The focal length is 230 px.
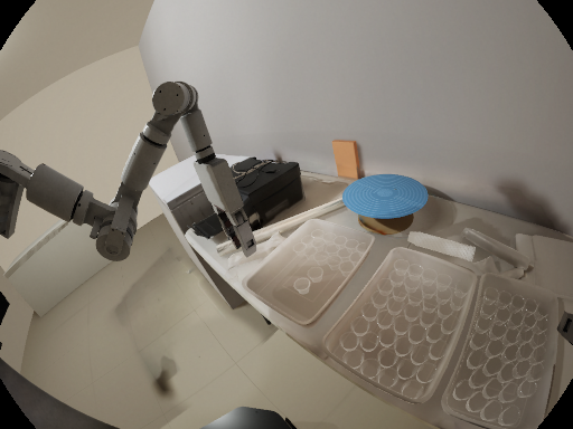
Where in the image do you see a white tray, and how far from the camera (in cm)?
(306, 308), 54.7 cm

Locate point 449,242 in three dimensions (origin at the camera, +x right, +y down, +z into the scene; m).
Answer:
(0.464, 0.081, 0.530)

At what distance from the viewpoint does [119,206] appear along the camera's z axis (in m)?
0.410

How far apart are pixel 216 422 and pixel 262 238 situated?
839 millimetres

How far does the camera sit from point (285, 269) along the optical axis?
0.688 m

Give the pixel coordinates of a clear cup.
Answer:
[406,366]

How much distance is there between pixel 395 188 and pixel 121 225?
81.3 cm

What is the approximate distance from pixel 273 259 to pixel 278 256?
19 millimetres

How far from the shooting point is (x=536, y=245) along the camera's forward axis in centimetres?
39.1

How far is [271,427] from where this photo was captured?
0.605 metres

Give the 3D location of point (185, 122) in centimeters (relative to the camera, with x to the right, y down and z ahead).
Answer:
(-22.6, -20.6, 44.4)

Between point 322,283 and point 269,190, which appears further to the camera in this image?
point 269,190

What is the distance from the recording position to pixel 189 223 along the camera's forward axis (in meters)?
1.165

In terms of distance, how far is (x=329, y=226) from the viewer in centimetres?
73.2

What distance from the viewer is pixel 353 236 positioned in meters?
0.677

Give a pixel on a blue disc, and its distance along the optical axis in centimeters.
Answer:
[382, 198], 70.5 centimeters

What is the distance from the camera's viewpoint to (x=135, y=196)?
46.8 cm

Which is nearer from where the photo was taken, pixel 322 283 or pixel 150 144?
pixel 150 144

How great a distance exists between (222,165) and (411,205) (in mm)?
555

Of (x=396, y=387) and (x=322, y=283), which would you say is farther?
(x=322, y=283)
